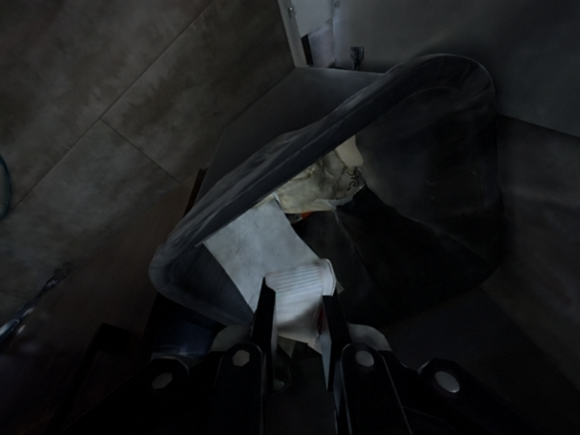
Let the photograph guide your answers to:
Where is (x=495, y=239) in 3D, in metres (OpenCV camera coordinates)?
(0.292, 0.031, 0.327)

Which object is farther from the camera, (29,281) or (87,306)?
(29,281)

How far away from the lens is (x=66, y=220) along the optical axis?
0.797m

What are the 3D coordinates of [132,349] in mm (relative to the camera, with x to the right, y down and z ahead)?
(-190, 159, 277)

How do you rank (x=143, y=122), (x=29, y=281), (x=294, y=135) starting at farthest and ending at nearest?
(x=29, y=281), (x=143, y=122), (x=294, y=135)

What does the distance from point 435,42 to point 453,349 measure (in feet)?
2.103

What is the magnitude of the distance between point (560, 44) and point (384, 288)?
1.241 feet

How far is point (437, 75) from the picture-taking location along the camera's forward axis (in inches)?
7.05

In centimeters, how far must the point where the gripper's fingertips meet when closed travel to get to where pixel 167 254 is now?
18.9

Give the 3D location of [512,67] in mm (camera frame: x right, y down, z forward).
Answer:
(178, -120, 184)

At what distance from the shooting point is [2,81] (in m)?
0.550

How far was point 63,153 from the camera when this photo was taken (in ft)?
2.188

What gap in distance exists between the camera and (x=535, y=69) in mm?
169

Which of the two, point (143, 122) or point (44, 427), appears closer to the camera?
point (44, 427)

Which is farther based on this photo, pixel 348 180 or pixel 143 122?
pixel 143 122

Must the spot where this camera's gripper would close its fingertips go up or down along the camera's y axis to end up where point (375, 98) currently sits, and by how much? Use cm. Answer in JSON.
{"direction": "up", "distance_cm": 13.0}

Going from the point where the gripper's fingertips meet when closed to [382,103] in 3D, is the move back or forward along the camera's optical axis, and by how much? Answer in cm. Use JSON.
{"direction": "forward", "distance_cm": 7.8}

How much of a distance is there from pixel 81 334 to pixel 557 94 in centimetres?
67.4

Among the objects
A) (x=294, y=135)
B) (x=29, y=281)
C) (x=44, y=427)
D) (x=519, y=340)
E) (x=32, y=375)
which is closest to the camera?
(x=294, y=135)

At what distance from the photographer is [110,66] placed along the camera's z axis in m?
0.565

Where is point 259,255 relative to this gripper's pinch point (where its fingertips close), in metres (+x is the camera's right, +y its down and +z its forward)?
(-0.059, 0.034, 0.313)

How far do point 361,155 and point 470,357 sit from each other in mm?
548

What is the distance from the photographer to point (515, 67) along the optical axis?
0.181 metres

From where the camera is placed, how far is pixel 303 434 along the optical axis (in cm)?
62.7

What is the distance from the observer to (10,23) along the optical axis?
0.495 metres

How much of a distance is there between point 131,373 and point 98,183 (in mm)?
711

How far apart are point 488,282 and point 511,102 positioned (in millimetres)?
484
